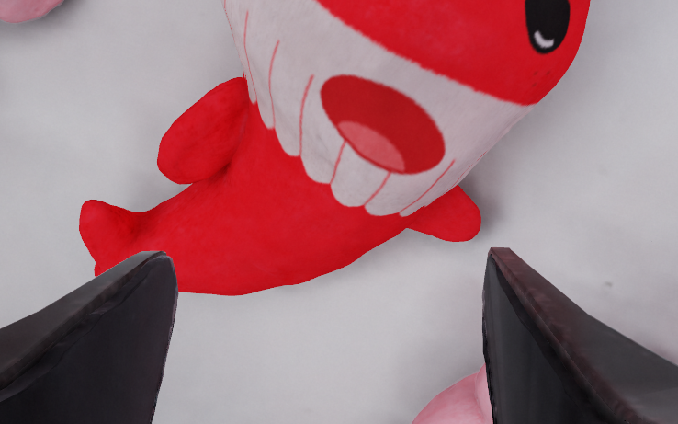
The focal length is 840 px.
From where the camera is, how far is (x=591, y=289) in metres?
0.32

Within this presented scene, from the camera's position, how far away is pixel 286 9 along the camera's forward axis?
0.23 meters

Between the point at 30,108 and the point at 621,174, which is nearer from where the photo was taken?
the point at 621,174

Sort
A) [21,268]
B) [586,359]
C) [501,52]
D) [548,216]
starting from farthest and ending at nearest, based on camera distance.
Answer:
[21,268] → [548,216] → [501,52] → [586,359]

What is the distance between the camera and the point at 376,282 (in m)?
0.34

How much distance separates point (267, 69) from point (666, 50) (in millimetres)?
146

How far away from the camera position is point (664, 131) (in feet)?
0.98

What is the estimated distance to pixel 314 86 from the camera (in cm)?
23.8

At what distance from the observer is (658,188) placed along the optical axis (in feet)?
1.00

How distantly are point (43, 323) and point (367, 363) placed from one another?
0.833 feet

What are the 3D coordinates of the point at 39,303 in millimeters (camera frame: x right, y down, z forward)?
(-133, 40, 382)

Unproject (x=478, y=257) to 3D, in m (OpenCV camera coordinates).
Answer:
(0.055, 0.018, 0.328)

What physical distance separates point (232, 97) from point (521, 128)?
0.365ft

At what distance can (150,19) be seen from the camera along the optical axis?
13.28 inches

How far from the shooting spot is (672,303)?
0.31m

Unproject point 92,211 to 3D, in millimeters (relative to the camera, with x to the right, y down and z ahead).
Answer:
(-83, 0, 287)

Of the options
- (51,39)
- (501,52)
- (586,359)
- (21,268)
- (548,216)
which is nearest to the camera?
(586,359)

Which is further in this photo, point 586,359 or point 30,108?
point 30,108

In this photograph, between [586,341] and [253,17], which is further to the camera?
[253,17]

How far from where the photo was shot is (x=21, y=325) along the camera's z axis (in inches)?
4.16

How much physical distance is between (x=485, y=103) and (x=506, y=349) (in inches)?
4.80

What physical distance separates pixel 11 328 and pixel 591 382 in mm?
69

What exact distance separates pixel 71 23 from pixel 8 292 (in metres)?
0.13
